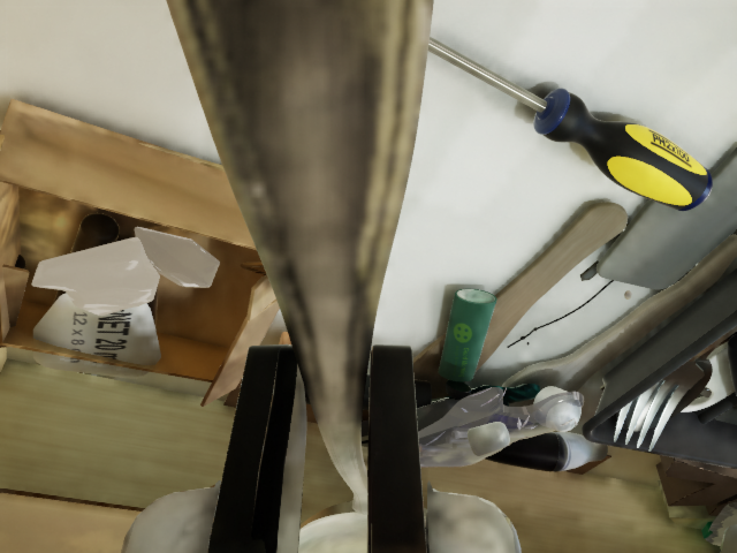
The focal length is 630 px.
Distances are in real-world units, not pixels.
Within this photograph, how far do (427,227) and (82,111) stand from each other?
7.42 inches

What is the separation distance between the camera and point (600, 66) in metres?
0.286

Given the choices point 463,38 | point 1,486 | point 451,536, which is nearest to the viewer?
point 451,536

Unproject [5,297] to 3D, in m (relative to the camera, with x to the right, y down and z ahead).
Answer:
(-0.203, 0.012, 0.353)

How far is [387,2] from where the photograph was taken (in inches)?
2.18

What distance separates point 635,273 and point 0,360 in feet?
1.415

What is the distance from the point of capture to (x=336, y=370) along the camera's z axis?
0.100 meters

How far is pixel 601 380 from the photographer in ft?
1.609

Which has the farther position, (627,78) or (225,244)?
(225,244)

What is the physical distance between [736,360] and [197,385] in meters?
0.385

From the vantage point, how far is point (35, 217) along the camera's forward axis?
13.69 inches

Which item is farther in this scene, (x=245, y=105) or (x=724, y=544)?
(x=724, y=544)

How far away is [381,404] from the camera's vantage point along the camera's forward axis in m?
0.094

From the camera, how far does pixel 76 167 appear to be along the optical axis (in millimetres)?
294

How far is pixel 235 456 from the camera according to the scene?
87 millimetres

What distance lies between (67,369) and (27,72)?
19.9cm

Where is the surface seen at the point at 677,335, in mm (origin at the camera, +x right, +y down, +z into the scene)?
(204, 39, 418)

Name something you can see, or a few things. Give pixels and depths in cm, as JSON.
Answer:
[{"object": "green cylinder", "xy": [472, 305], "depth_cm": 39.0}, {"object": "wooden spatula", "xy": [541, 277], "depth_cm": 38.7}, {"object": "wooden spoon", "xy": [618, 336], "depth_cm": 43.2}, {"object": "serving fork", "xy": [692, 371], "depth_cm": 44.4}]
